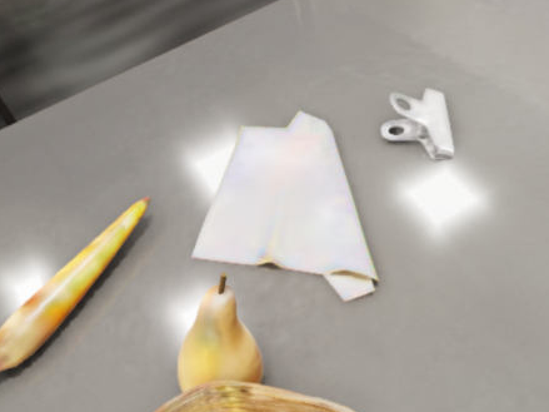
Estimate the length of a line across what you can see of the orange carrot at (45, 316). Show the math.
Physical size ≈ 3.4 cm
Edge pixels: (28, 299), (56, 328)
Size in pixels = √((56 − 28)² + (328 − 299)²) = 40 px
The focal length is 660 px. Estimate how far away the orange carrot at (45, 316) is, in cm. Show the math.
Depth = focal length × physical size ÷ size in pixels = 660 × 3.4 ÷ 40 = 56.1 cm
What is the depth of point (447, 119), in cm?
64.8
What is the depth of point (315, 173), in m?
0.636
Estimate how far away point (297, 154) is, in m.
0.657
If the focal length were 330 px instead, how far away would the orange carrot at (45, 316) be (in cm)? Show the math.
Depth = focal length × physical size ÷ size in pixels = 330 × 3.4 ÷ 40 = 28.1 cm
